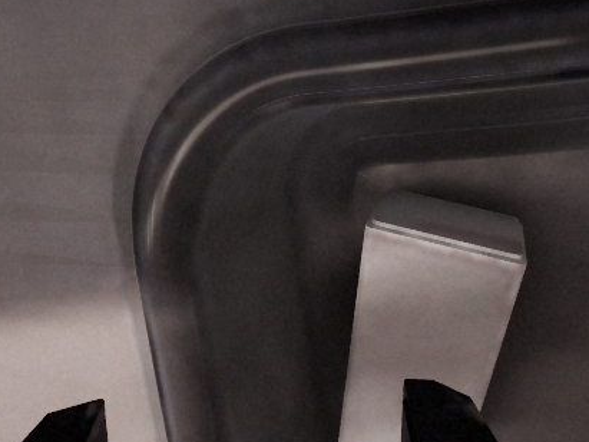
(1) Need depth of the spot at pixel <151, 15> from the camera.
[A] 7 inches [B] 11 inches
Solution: [A] 7 inches
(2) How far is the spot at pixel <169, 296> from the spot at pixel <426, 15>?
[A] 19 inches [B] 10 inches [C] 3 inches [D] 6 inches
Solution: [C] 3 inches
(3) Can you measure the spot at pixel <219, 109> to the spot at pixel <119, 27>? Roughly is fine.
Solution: 1 inch
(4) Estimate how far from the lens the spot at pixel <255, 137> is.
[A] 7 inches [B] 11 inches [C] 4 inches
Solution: [A] 7 inches
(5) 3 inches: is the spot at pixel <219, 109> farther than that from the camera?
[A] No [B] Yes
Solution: [B] Yes
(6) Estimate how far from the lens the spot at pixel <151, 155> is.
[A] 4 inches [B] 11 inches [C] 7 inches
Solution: [C] 7 inches
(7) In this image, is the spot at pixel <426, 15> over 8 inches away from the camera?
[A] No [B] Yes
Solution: [A] No
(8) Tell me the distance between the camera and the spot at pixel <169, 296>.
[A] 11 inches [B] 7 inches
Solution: [B] 7 inches
